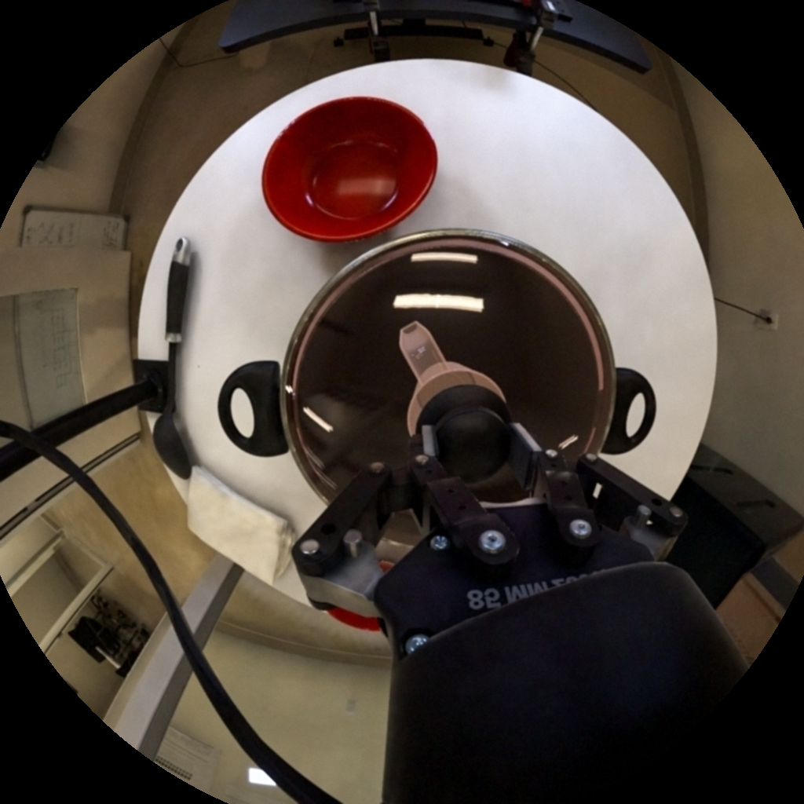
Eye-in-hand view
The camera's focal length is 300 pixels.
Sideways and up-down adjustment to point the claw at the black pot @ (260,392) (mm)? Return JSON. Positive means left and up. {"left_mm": 150, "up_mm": 12}
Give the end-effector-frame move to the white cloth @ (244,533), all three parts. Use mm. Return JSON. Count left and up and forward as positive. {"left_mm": 269, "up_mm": -223, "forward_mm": 123}
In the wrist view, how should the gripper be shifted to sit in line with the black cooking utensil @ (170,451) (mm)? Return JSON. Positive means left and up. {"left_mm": 347, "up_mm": -88}
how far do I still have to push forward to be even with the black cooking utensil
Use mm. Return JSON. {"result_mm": 111}
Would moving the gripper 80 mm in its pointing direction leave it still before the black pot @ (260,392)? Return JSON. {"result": false}
